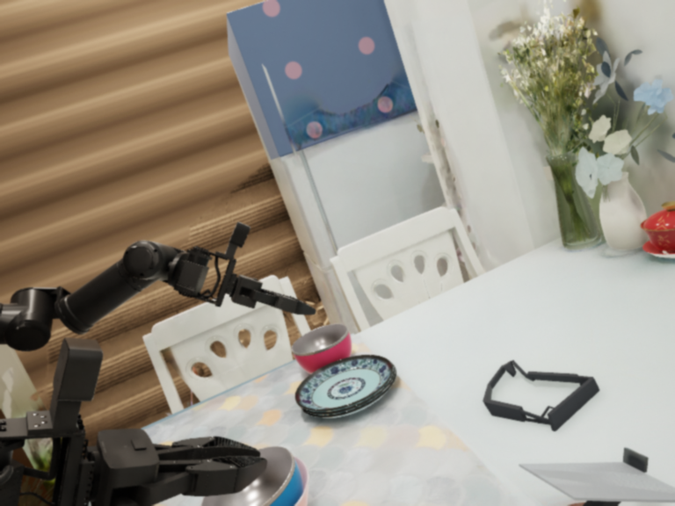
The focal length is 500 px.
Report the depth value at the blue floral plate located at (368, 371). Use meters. 0.909 m
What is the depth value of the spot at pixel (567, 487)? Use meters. 0.439 m
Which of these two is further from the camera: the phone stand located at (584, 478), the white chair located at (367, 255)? the white chair
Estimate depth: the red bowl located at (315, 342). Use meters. 1.067 m
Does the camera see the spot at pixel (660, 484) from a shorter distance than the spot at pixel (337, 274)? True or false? true
